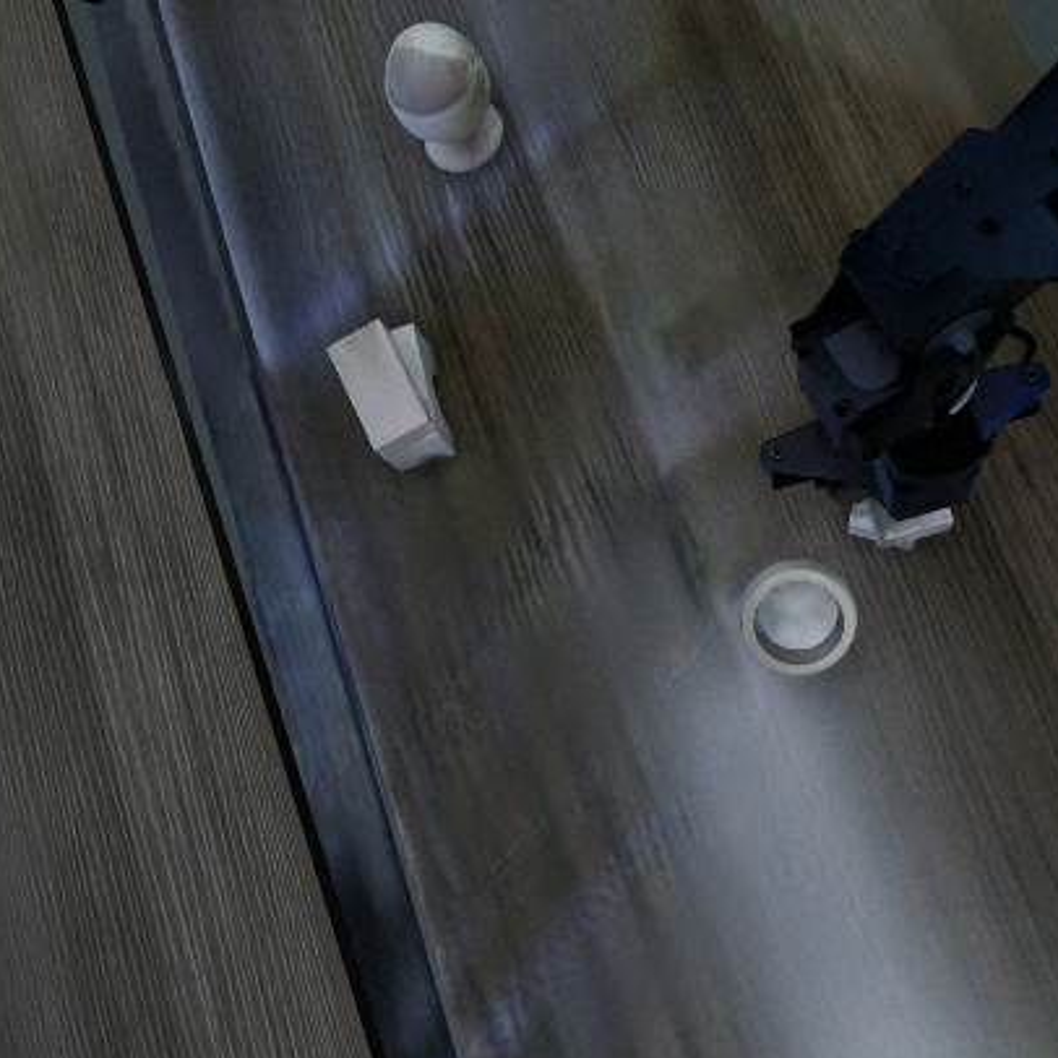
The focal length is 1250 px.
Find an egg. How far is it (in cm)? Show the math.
Position in the image: (423, 50)
Edge pixels: (386, 67), (474, 67)
Size in the image = 474 - 386 = 88 px
True size ~ 4.1 cm
Distance = focal length * true size / size in the image = 1250 * 4.1 / 88 = 58.2 cm
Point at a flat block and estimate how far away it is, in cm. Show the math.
Position in the image: (366, 379)
Edge pixels: (353, 334), (409, 445)
Size in the image = sqrt((409 - 353)**2 + (445 - 334)**2) = 124 px
True size ~ 6.0 cm
Distance = focal length * true size / size in the image = 1250 * 6.0 / 124 = 60.5 cm
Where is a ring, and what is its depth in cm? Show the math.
Position in the image: (829, 582)
Edge pixels: (740, 617), (856, 617)
Size in the image = 856 - 740 = 116 px
True size ~ 4.1 cm
Distance = focal length * true size / size in the image = 1250 * 4.1 / 116 = 44.2 cm
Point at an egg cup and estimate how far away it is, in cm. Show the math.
Position in the image: (472, 142)
Edge pixels: (412, 133), (489, 90)
Size in the image = sqrt((489 - 412)**2 + (133 - 90)**2) = 88 px
True size ~ 4.2 cm
Distance = focal length * true size / size in the image = 1250 * 4.2 / 88 = 59.7 cm
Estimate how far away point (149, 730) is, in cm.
47.2
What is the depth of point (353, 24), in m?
0.682
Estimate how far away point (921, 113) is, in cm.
59.1
